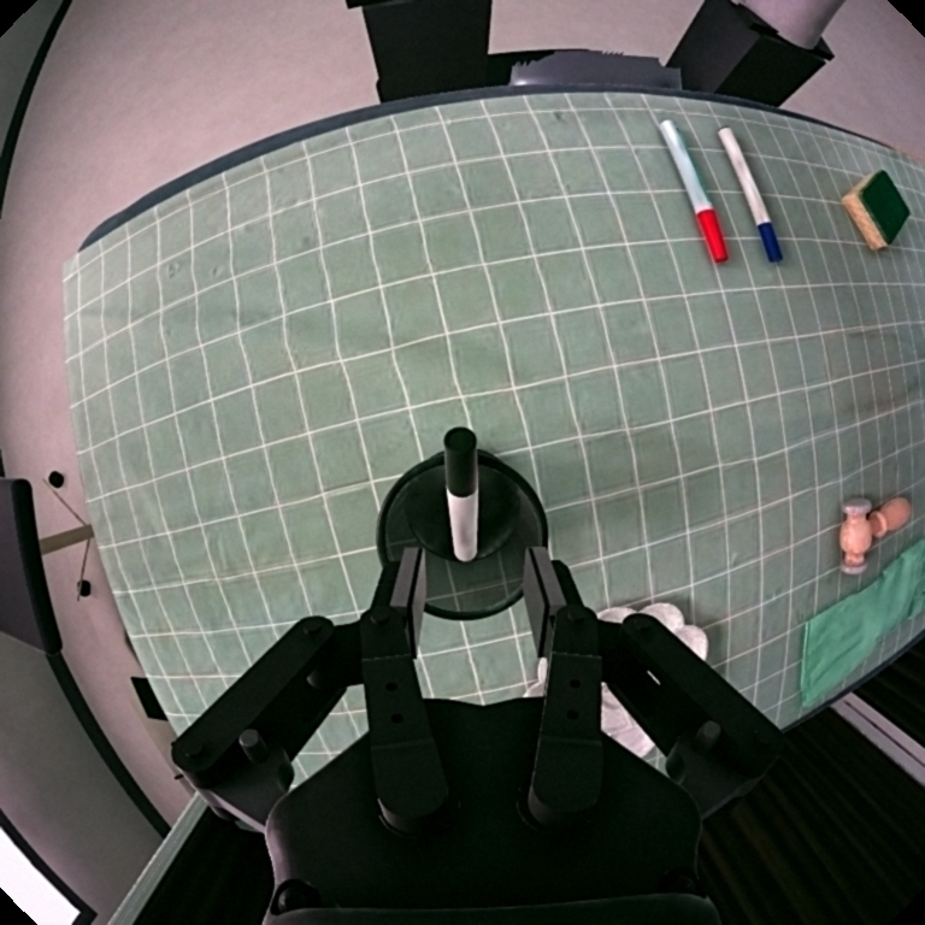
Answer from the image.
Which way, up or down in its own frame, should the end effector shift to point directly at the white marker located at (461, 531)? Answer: down
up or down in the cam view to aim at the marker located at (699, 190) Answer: up
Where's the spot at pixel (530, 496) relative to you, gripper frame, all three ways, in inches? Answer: right by 1.2 inches / up by 0.1 inches / forward by 2.6 inches
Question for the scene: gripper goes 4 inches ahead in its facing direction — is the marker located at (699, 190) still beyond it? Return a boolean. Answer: true
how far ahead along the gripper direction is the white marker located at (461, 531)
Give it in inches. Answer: ~3.7 inches
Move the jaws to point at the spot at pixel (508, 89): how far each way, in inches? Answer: right by 1.4 inches / up by 12.1 inches
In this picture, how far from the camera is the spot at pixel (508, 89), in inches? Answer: ~11.1 inches
